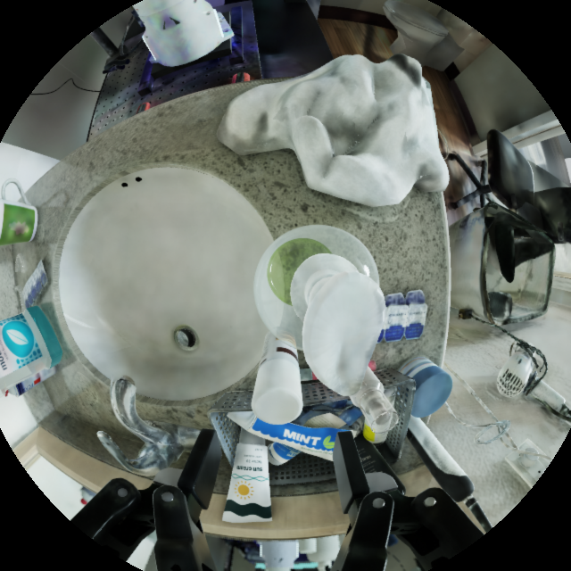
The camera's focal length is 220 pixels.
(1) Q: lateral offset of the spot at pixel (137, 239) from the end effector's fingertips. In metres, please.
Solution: 0.267 to the left
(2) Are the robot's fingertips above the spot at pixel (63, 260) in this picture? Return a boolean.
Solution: False
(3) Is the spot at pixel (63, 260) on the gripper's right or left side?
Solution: left
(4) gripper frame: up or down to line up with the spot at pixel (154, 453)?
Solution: down
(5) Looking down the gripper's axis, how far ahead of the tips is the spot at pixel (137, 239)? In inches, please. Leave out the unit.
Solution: 10.4
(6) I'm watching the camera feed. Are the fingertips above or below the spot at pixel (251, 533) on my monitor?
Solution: Above
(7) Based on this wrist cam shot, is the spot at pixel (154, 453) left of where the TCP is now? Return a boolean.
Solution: True
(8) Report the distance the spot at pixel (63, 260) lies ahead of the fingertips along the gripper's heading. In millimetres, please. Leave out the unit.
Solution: 177
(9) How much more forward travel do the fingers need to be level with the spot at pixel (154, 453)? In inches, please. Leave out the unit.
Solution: 3.3
